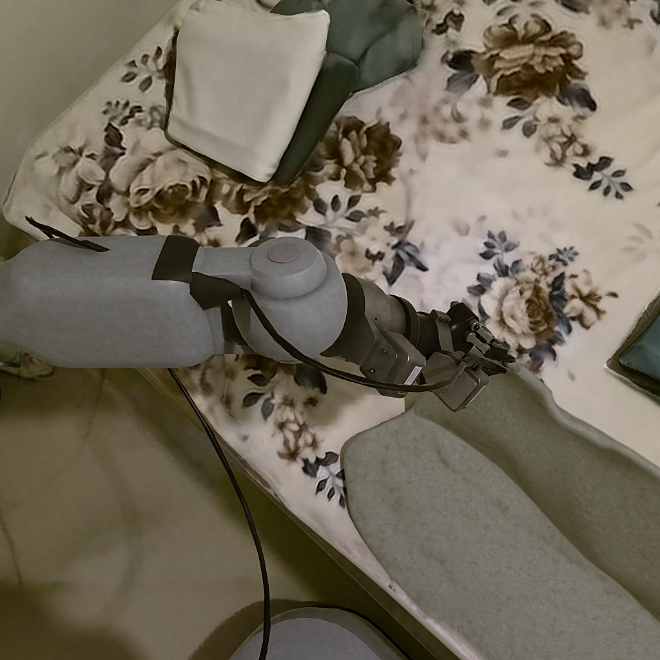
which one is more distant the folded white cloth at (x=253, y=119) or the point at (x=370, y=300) the folded white cloth at (x=253, y=119)
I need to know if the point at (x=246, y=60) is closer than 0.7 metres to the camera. no
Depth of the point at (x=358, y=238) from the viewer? ~1.101 metres
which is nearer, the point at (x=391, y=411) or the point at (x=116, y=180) the point at (x=391, y=411)
